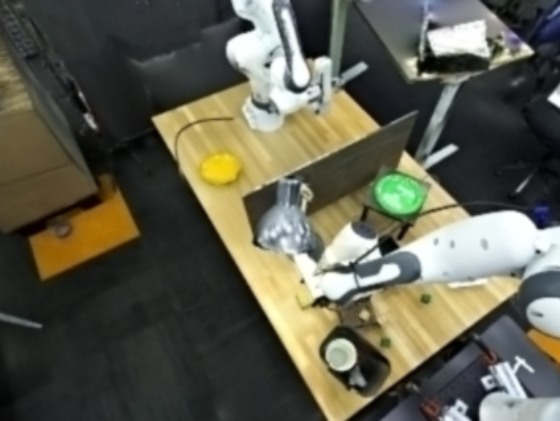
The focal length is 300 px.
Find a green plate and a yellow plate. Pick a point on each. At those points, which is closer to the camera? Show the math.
Green plate: at (393, 192), depth ≈ 110.3 cm
Yellow plate: at (214, 163), depth ≈ 132.3 cm
Comparison: 110.3 < 132.3
Closer: green plate
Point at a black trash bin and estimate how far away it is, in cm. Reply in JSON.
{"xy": [370, 358], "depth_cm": 92.8}
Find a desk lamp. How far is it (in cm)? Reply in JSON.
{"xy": [293, 241], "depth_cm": 67.2}
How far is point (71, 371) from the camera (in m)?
1.627
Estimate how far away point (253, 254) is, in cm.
115.3
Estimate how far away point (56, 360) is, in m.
1.650
